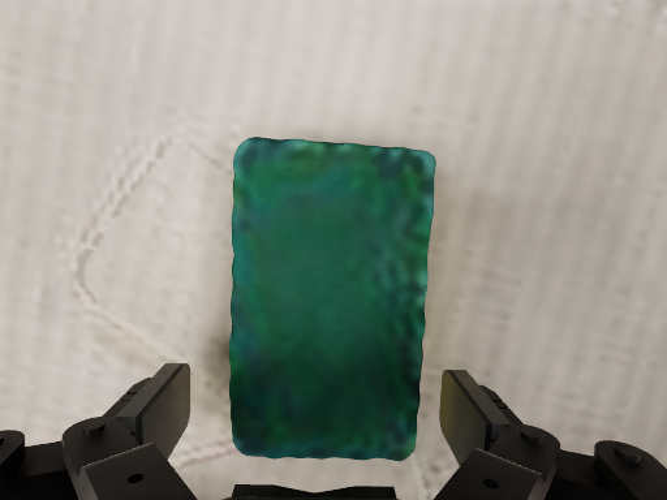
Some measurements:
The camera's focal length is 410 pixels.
Can you tell how far point <287, 104> is from the camera, in meters? No need to be exact. Digits only.
Answer:
0.15
How far are point <597, 416> and point <265, 90> from each other, in meters? No need to be exact. Digits only.
Answer:
0.19
Depth reading at point <123, 259>, in meters? No need to be exact. Digits only.
Answer:
0.16
Is point <597, 416> less than 0.4 m out from the lens?
Answer:
yes
Give the depth of point <52, 175> relative to the camera. Measure in meters. No need to be exact. Digits only.
Answer:
0.16
What distance separates point <33, 307> from the camera, in meters? No need to be exact. Digits only.
Answer:
0.16
